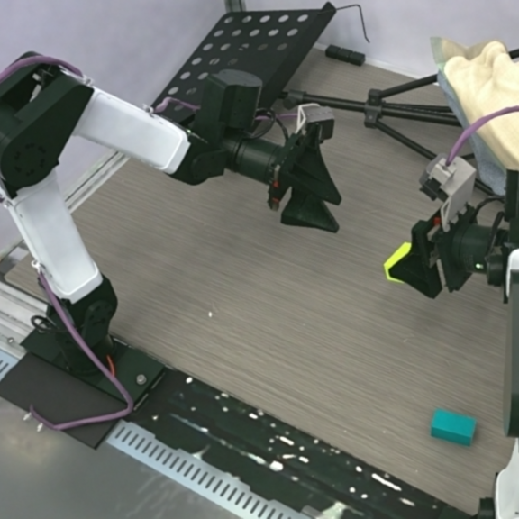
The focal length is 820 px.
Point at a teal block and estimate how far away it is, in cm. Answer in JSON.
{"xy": [457, 426], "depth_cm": 100.3}
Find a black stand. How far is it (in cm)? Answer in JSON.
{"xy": [273, 63], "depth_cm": 142.7}
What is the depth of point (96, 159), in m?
1.464
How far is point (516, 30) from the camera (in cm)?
135.8
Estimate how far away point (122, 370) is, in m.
1.089
